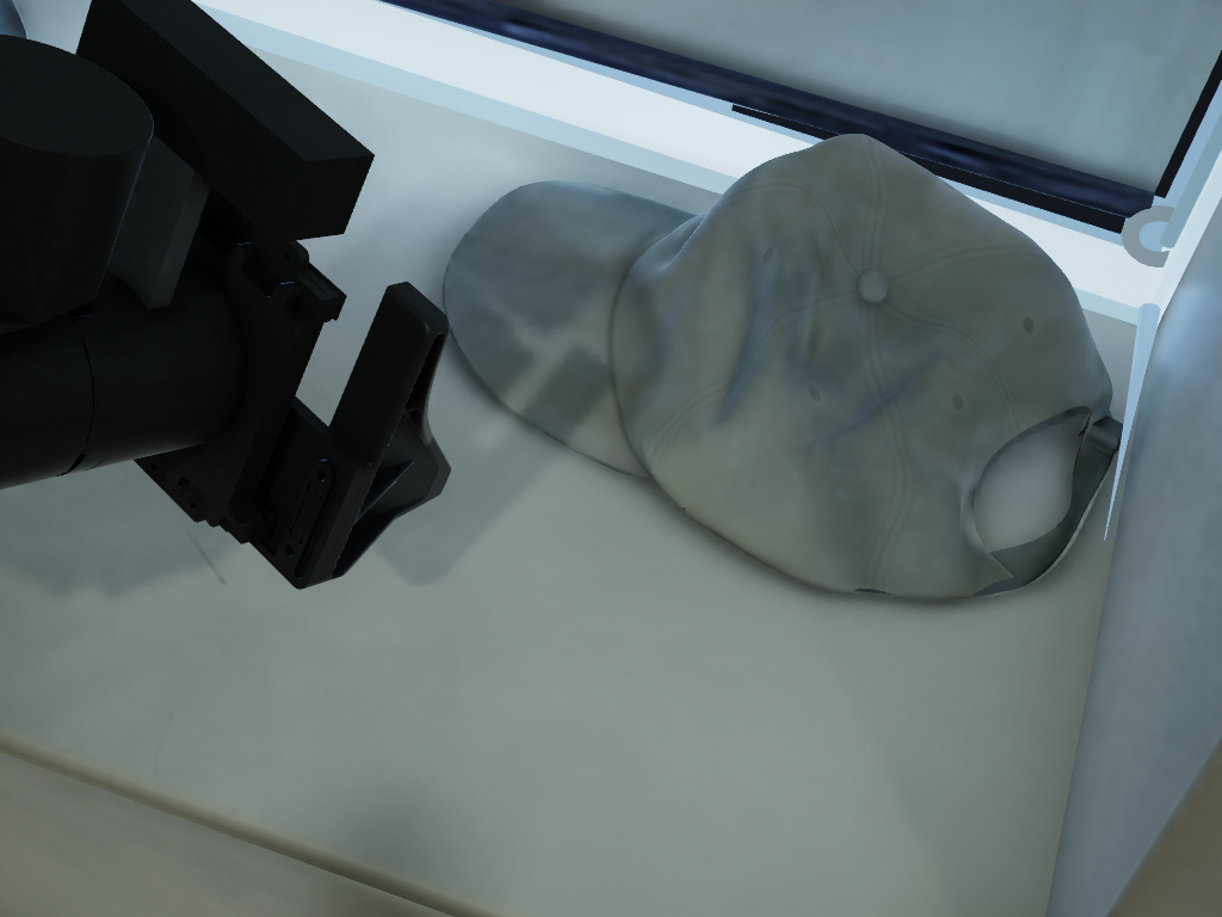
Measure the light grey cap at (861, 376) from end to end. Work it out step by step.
Actual size ≈ 27.7 cm
Endpoints: (536, 182), (1089, 512)
Apparent size = √((1089 − 536)² + (512 − 182)²) = 644 px
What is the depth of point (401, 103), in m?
0.935
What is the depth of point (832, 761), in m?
0.714
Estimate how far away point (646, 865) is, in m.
0.671
